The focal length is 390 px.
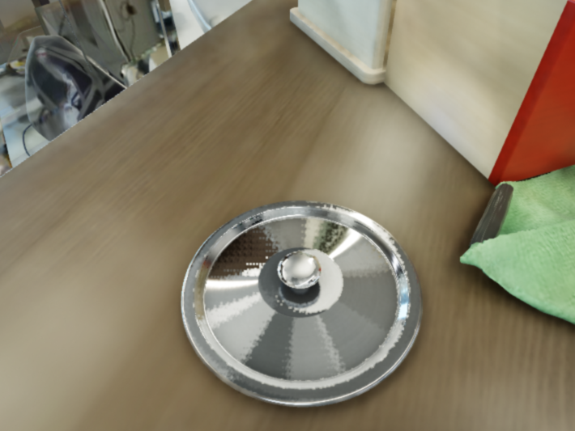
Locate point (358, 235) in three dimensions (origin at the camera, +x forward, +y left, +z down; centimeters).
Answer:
(18.3, -3.3, 1.0)

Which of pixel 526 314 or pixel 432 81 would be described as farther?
pixel 432 81

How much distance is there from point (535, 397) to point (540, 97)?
4.70 inches

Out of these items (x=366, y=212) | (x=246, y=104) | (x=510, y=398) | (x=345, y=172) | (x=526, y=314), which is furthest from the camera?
(x=246, y=104)

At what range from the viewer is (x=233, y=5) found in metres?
0.992

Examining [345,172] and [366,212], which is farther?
[345,172]

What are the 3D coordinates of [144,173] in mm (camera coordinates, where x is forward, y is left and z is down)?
(222, 82, -24)

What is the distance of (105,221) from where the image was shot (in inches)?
7.70

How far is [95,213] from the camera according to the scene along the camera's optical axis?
7.87 inches

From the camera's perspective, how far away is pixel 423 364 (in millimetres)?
140

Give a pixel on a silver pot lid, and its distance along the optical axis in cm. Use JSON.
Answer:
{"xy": [329, 297], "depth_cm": 15.6}

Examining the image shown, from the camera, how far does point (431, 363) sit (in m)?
0.140

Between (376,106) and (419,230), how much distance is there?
0.113 meters

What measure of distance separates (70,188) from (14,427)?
12.5 centimetres

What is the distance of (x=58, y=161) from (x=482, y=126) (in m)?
0.240

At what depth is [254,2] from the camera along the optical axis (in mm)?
419

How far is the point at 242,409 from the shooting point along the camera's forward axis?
0.131 metres

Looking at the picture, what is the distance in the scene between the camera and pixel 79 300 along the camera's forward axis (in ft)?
0.537
